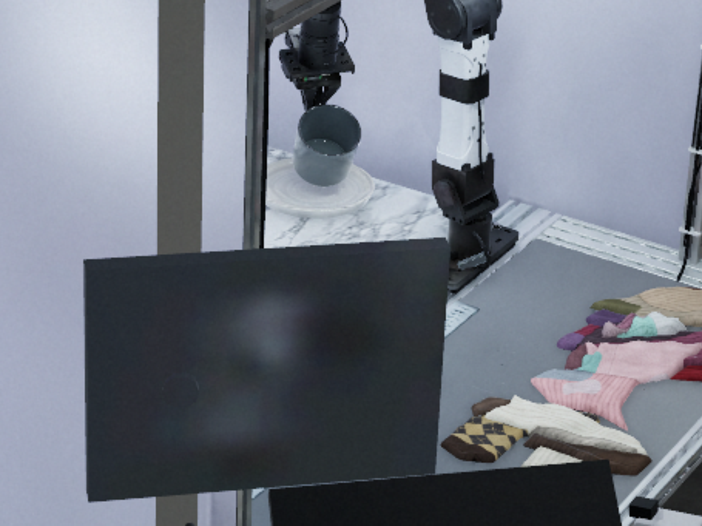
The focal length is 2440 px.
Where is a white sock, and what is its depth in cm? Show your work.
Pixel: (583, 429)
Edges: (474, 404), (638, 441)
Apparent size = sqrt((638 - 474)**2 + (441 - 404)**2) = 168 px
Physical size ~ 22.1 cm
Distance from the camera = focal length * physical size / apparent size = 2440 * 22.1 / 168 = 321.0 cm
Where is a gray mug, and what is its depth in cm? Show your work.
Pixel: (334, 128)
Edges: (311, 184), (337, 105)
Apparent size = sqrt((337 - 311)**2 + (184 - 105)**2) = 83 px
Physical size ~ 12.4 cm
Distance from the camera = focal length * physical size / apparent size = 2440 * 12.4 / 83 = 364.5 cm
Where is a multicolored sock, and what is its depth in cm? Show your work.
Pixel: (622, 330)
Edges: (603, 326), (680, 322)
Apparent size = sqrt((680 - 603)**2 + (326 - 322)**2) = 77 px
Physical size ~ 11.0 cm
Distance from the camera = focal length * physical size / apparent size = 2440 * 11.0 / 77 = 348.6 cm
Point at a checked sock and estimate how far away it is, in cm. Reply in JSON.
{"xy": [477, 434], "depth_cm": 313.2}
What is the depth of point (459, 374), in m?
3.277
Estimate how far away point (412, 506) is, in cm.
229.0
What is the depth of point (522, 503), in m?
2.308
